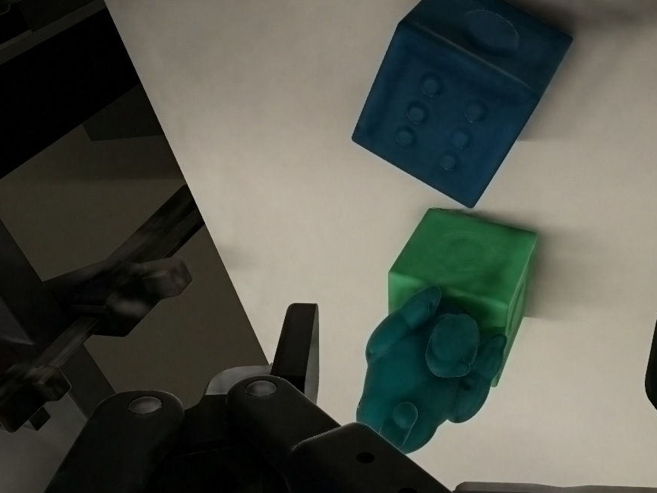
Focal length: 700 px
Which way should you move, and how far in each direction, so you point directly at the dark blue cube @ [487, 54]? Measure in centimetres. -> Move the gripper 1.4 centimeters to the right and 5.8 centimeters up.
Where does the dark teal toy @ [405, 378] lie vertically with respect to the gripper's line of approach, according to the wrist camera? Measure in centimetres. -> Approximately 6.4 centimeters down.
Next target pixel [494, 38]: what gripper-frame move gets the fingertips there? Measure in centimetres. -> 1.7 centimeters to the right, 6.2 centimeters up and 10.3 centimeters forward in the gripper frame.
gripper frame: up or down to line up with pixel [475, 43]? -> To aim directly at pixel [475, 43], the end effector must shift, in its own frame, up.
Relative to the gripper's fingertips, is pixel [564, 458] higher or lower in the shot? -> In the shot, pixel [564, 458] appears lower than the gripper's fingertips.
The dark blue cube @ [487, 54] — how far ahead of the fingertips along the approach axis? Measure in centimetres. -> 9.6 centimeters forward.
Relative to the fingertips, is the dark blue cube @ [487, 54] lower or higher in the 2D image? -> The dark blue cube @ [487, 54] is higher in the 2D image.
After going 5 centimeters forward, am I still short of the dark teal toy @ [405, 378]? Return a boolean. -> True
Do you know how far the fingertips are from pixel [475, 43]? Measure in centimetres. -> Around 11.6 centimeters, I'd say.
